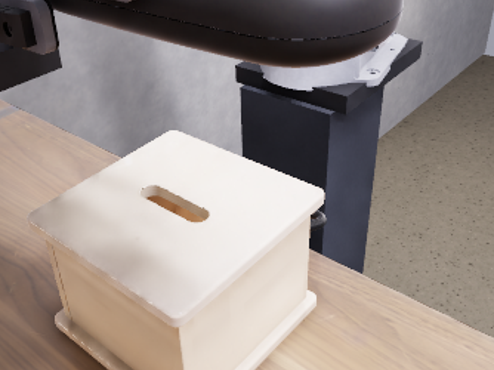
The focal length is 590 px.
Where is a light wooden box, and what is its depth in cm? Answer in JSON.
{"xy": [221, 287], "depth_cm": 34.3}
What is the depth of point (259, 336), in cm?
42.2
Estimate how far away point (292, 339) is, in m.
0.44
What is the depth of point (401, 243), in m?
1.79
